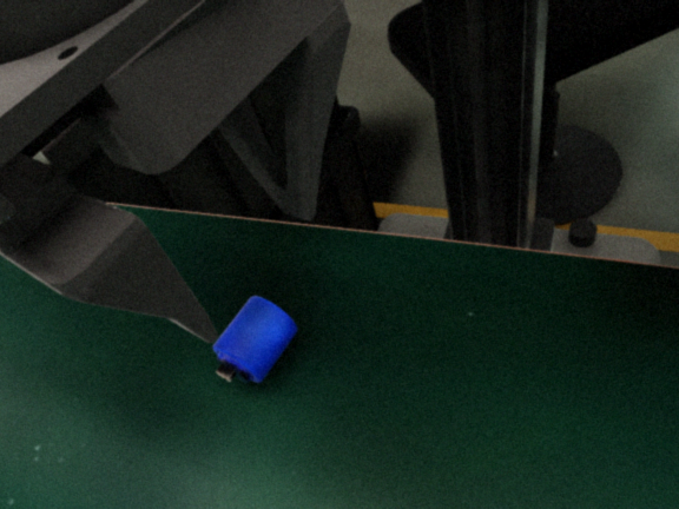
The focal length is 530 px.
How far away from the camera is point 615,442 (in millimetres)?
215

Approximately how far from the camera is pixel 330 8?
0.431ft

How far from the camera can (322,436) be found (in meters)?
0.244

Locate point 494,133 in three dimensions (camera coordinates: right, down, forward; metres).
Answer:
(0.169, -0.132, 0.584)

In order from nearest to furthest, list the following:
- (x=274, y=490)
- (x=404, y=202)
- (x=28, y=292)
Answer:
(x=274, y=490) → (x=28, y=292) → (x=404, y=202)

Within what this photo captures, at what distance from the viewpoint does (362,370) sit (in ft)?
0.852

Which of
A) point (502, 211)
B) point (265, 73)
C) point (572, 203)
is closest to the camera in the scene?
point (265, 73)

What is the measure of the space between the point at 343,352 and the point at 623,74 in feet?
4.665

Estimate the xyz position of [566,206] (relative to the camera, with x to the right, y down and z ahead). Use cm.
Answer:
(48.6, -10.2, 115.0)

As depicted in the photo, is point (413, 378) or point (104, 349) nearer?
point (413, 378)

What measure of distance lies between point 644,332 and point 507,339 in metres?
0.058

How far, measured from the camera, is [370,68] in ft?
5.489

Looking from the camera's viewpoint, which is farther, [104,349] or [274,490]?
[104,349]

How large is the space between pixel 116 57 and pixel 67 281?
4.2cm

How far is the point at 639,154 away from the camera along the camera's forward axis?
1211mm

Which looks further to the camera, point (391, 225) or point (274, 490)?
point (391, 225)

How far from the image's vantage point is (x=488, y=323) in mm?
260

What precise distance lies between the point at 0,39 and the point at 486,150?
0.553 meters

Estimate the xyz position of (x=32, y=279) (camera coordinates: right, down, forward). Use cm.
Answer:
(-21.6, 1.8, 36.0)

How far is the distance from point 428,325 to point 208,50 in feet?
0.625

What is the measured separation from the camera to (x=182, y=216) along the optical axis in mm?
363

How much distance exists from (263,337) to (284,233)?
9.2 centimetres

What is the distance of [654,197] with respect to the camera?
1133 millimetres
